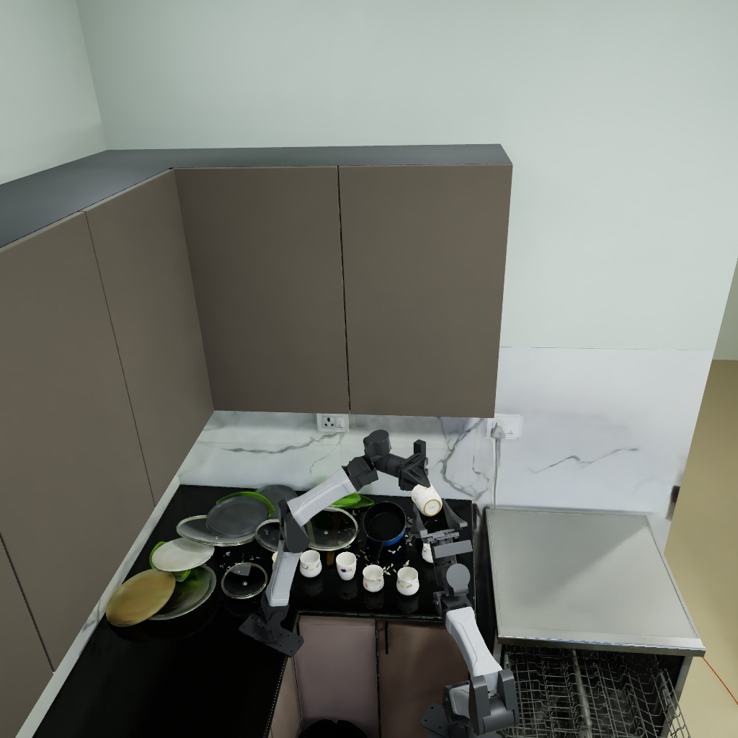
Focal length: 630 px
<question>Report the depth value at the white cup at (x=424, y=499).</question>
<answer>around 1.6 m</answer>
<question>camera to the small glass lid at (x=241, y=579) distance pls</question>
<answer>around 2.0 m</answer>
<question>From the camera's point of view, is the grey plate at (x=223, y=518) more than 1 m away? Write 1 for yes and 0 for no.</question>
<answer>1</answer>
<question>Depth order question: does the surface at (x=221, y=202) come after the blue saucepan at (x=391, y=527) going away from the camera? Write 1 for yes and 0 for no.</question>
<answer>0</answer>
